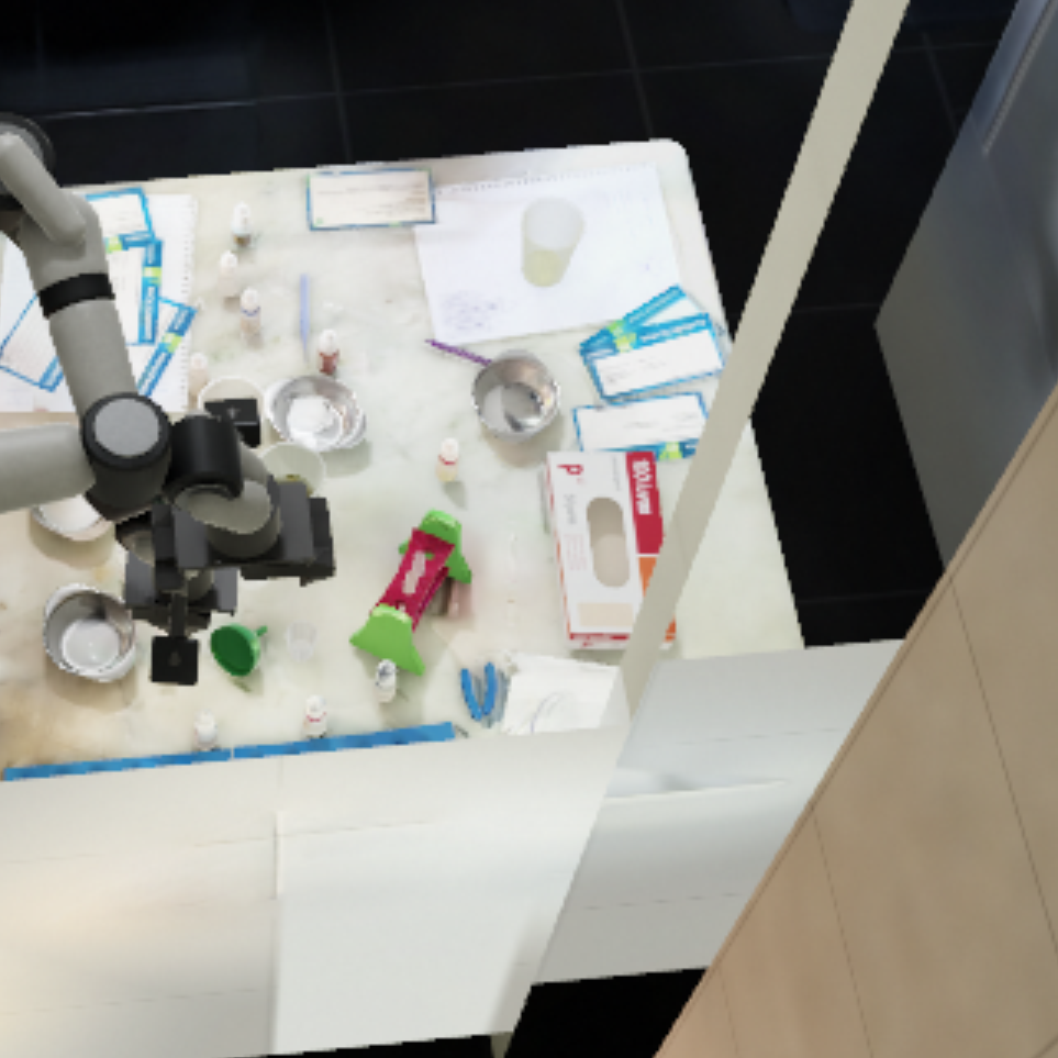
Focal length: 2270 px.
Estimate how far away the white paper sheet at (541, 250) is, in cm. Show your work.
True size ≈ 27.6 cm
Edges: (422, 270), (668, 229)
Apparent size = √((668 - 422)² + (270 - 229)²) = 249 px
Distance from the camera = focal length · true size / apparent size = 2270 · 27.6 / 249 = 251.6 cm
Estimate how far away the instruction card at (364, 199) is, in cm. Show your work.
True size ≈ 14.0 cm
Edges: (307, 202), (434, 196)
Apparent size = √((434 - 307)² + (202 - 196)²) = 127 px
Distance from the camera = focal length · true size / apparent size = 2270 · 14.0 / 127 = 250.2 cm
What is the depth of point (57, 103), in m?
3.577
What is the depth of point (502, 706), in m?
2.194
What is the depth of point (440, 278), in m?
2.441
